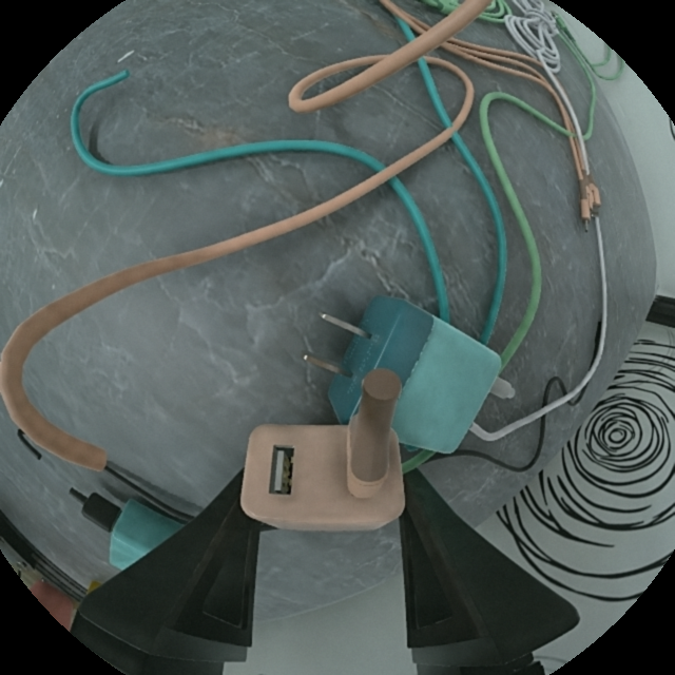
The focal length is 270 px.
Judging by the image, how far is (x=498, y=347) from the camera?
111 millimetres

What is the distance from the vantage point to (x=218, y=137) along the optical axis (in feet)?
0.234

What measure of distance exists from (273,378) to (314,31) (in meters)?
0.149

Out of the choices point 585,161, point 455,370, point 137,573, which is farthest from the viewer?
point 585,161

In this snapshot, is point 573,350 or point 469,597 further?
point 573,350

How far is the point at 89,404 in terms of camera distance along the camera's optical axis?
0.079 meters

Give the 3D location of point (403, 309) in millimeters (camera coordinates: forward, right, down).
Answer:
(69, 17, -7)

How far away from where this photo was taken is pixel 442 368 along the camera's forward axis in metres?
0.075

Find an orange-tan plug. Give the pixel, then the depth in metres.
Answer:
[339, 484], 0.058 metres

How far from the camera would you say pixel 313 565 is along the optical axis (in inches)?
4.70

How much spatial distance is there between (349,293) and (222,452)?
0.078 meters

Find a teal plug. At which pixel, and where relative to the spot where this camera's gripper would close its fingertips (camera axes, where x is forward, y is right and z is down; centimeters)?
(449, 402), offset (-1.5, 3.8, -3.5)

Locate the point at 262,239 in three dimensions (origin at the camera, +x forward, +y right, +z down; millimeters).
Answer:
(68, -20, -26)

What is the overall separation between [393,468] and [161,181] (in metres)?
0.114

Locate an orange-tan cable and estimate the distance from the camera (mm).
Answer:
(165, 265), 50 mm

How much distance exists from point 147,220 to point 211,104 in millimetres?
49

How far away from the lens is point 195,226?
77 mm

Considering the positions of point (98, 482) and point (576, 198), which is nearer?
point (98, 482)

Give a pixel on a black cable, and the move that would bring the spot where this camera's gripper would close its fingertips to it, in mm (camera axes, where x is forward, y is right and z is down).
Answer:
(464, 452), offset (23, 66, 2)

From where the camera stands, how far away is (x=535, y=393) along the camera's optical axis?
0.124 m

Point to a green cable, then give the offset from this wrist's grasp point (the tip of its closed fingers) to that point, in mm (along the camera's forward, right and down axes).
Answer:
(527,322), offset (-9, 73, -60)

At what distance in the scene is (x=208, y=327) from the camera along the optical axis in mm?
85
